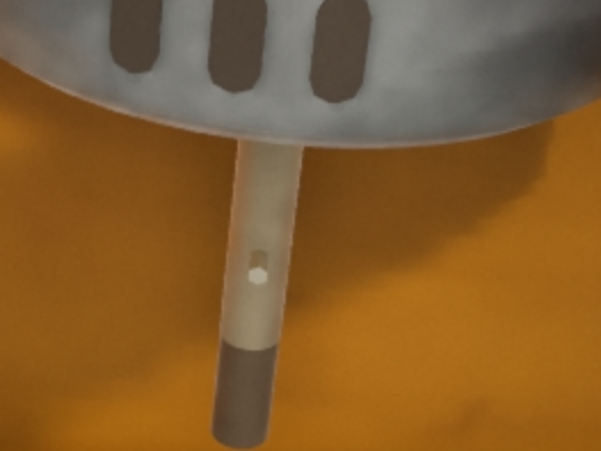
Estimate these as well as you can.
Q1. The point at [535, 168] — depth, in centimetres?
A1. ~22.1 cm

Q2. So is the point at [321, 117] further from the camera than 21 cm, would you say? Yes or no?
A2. No

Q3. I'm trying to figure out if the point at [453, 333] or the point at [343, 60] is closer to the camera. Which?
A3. The point at [343, 60]

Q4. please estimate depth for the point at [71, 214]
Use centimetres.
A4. ~22.5 cm

